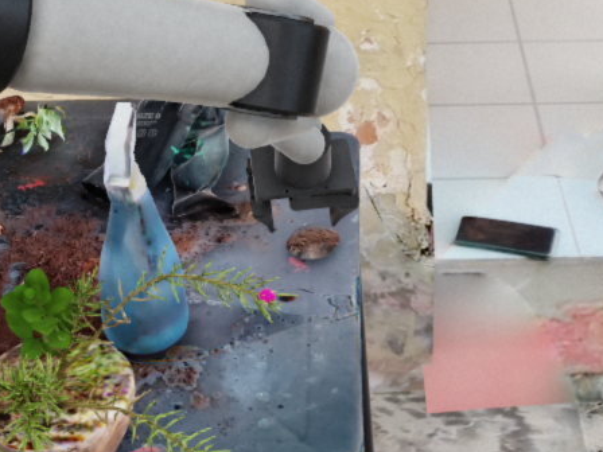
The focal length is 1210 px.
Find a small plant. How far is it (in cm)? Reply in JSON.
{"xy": [51, 121], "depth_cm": 146.6}
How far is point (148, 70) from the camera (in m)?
0.723
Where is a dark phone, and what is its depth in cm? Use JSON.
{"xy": [518, 236], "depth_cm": 200.3}
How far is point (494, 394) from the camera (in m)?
2.078
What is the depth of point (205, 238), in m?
1.353
